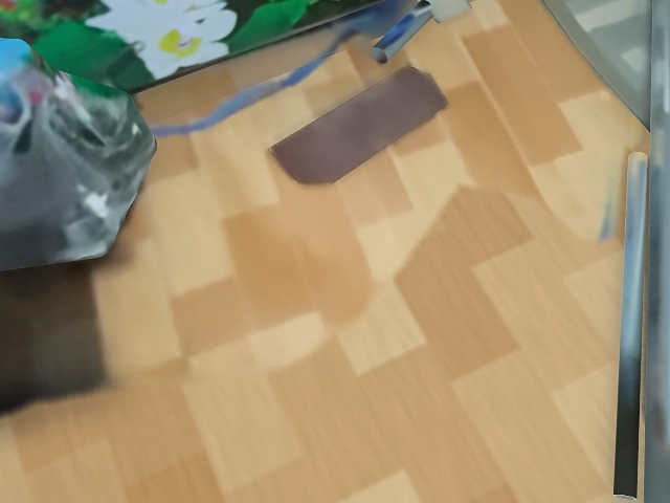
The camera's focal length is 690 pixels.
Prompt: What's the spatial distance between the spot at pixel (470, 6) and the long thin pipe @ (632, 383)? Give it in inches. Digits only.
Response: 21.0

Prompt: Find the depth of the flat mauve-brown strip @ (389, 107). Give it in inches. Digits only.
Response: 34.1

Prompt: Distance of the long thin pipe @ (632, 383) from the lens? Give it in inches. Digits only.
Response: 27.3

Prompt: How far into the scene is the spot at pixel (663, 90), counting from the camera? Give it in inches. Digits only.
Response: 33.1

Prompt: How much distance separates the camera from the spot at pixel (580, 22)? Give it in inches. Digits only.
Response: 36.3

